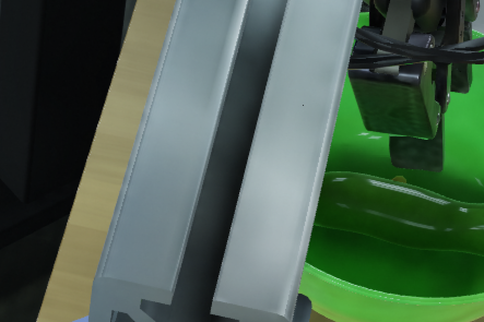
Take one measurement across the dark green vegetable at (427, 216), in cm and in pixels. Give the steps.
Physical size ≈ 2.5 cm
Opposite edges: (420, 249), (433, 192)
Size in pixels = √((433 - 420)² + (249 - 192)²) = 58 px
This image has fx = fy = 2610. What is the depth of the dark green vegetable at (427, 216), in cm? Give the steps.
Distance from the camera = focal length · physical size / size in pixels = 2610 · 2.5 / 58 = 112.5 cm
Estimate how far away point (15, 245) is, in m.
2.061
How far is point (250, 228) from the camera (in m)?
0.528
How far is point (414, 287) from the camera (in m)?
1.100
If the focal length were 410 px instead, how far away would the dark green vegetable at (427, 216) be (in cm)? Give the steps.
Distance from the camera = focal length · physical size / size in pixels = 410 · 2.5 / 58 = 17.7 cm
